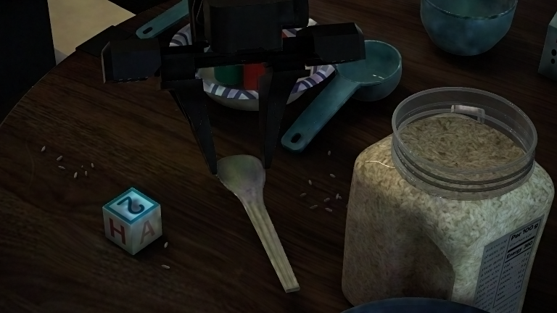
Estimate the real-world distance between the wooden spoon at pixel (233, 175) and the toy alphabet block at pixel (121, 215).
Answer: Approx. 8.7 cm.
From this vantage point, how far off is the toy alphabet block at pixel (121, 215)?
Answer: Approx. 68.9 cm.
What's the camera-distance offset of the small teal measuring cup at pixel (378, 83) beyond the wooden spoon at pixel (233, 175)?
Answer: Approx. 11.2 cm.
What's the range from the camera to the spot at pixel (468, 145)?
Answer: Approx. 60.7 cm.
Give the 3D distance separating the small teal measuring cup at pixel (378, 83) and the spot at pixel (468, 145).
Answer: Approx. 22.9 cm.
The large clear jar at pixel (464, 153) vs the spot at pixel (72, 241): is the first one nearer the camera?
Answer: Yes.
